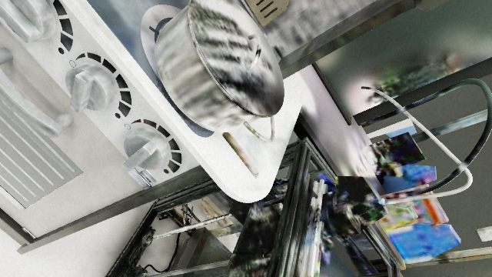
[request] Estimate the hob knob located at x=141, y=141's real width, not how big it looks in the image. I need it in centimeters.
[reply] 4.4
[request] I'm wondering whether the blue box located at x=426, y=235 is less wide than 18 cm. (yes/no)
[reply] yes
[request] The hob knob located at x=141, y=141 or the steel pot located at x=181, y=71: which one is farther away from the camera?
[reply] hob knob
